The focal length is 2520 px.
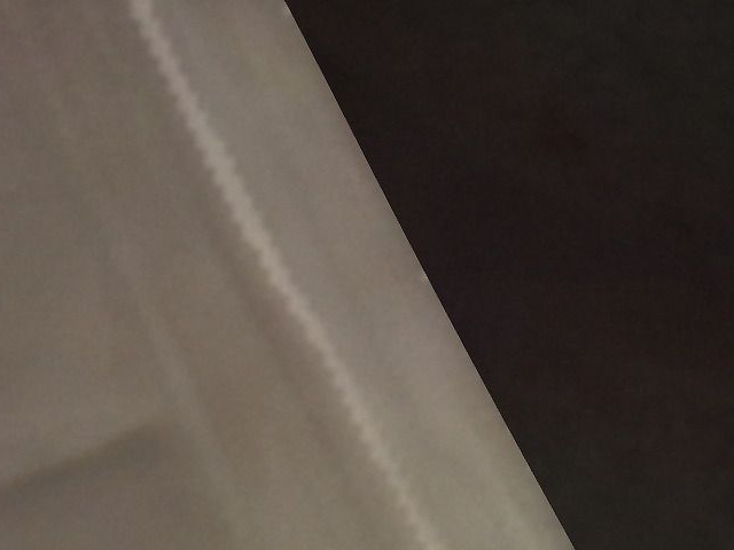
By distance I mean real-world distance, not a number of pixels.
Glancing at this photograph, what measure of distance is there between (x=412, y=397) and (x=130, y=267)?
7.8 cm

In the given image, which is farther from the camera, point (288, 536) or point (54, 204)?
point (54, 204)

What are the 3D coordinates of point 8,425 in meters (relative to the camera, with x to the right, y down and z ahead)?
(-0.086, 0.036, 0.606)

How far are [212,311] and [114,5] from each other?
0.308 feet

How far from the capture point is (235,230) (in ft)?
2.063

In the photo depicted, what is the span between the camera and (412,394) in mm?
614

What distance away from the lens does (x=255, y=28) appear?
2.182 feet

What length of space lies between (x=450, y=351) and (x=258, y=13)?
110 mm

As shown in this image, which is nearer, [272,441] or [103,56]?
[272,441]

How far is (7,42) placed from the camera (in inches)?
25.93

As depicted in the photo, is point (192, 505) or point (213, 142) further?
point (213, 142)

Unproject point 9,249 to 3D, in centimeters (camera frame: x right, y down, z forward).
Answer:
(-8.9, -0.6, 62.9)

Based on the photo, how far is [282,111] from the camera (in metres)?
0.652

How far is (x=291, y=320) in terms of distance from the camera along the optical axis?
2.026ft

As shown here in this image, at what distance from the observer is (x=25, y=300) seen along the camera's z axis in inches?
24.50

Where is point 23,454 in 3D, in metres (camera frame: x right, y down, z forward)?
(-0.082, 0.043, 0.602)

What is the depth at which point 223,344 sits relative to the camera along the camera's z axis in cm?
61.5

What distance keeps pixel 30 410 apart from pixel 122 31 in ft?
0.357

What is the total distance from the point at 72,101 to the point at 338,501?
0.432 ft

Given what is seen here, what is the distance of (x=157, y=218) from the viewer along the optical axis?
2.073ft

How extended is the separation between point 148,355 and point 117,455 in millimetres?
28
